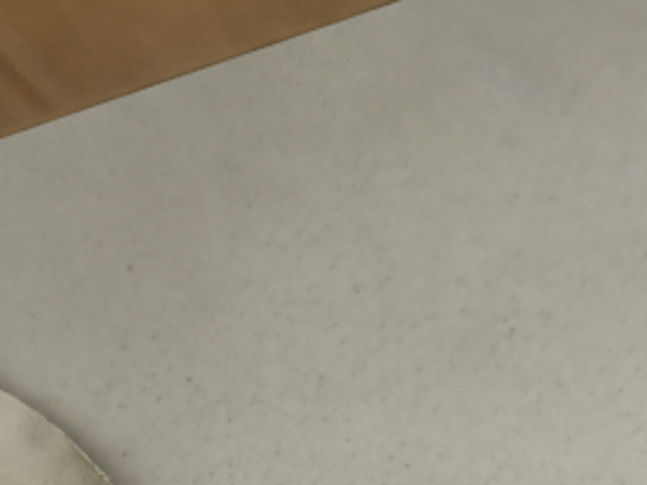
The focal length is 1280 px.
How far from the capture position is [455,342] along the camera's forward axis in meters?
0.71

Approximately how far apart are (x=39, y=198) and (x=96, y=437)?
151mm

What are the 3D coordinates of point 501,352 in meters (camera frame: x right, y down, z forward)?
(0.097, 0.060, 0.702)

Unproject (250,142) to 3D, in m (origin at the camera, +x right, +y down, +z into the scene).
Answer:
(-0.044, -0.060, 0.759)

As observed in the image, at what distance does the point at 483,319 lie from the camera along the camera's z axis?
0.71 metres

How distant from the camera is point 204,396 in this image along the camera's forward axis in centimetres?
72.1

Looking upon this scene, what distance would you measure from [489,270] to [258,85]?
17.9cm

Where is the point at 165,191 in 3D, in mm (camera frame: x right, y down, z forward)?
(-94, -31, 759)

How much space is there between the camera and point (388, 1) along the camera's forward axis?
0.22 m

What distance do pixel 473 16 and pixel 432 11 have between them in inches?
0.97

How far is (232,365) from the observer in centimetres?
72.3

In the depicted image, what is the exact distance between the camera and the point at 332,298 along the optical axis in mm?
725

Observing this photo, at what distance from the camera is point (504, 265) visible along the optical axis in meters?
0.71

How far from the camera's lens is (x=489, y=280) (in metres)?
0.71

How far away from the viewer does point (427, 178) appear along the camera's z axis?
0.74 m

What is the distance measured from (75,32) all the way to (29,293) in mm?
574
